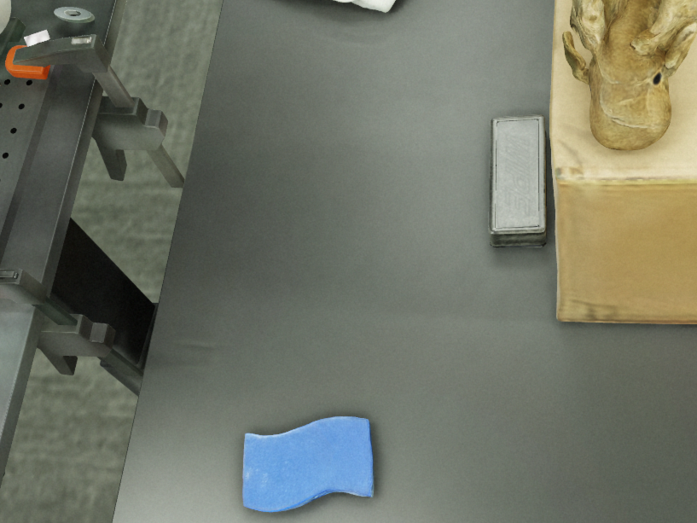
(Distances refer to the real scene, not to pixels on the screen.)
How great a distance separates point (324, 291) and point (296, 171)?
138 mm

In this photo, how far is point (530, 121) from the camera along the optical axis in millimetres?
943

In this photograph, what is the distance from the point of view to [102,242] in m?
1.874

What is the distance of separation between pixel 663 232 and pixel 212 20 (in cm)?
151.1

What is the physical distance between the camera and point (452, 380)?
0.882 m

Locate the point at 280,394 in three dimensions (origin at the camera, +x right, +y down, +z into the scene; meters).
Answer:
(-0.062, 0.121, 0.909)

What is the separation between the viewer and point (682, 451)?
81.9cm

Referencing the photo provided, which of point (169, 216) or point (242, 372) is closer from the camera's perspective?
point (242, 372)

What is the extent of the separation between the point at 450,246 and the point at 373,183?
0.346ft

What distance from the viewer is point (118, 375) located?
1.235 m

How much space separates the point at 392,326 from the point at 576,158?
310 millimetres

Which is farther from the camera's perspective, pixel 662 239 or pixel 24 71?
pixel 24 71

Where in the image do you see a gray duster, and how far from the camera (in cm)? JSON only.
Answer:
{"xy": [516, 191], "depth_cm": 91.5}

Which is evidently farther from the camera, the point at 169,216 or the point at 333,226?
the point at 169,216

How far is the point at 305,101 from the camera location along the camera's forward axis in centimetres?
104.2

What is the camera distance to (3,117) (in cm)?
91.0

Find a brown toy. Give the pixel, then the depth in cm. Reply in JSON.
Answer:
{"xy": [635, 84], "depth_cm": 61.9}

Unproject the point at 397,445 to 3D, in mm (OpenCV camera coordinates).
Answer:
(42, 160, 867)

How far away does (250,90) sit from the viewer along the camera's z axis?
106.2 centimetres
